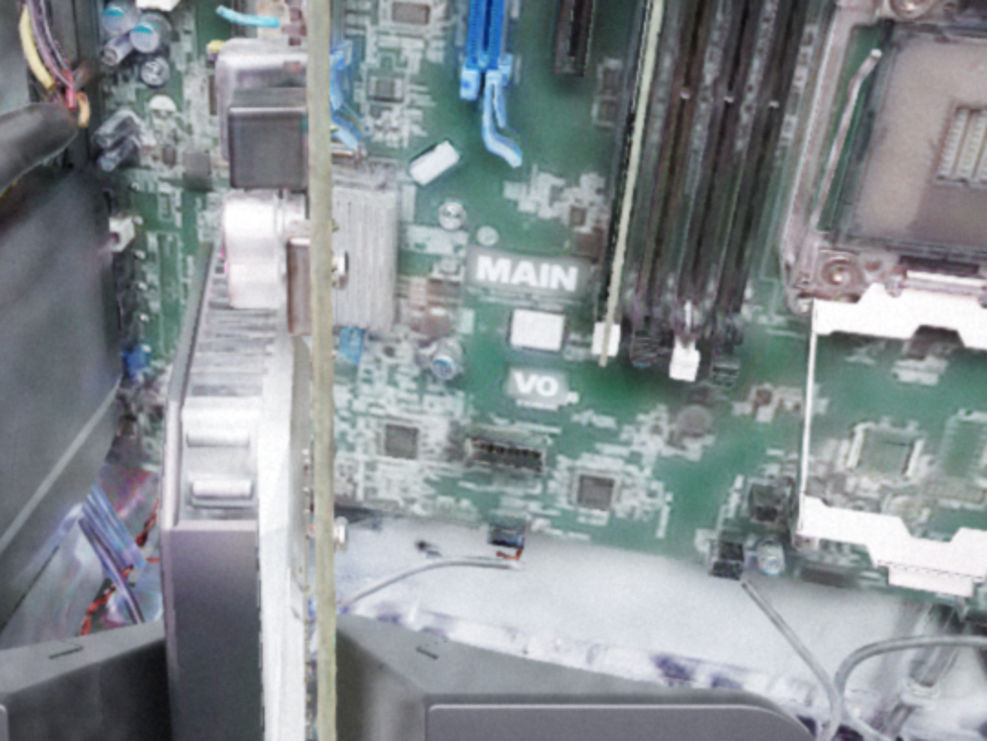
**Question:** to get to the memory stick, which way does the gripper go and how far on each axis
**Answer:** right by 72 millimetres, up by 73 millimetres, forward by 105 millimetres

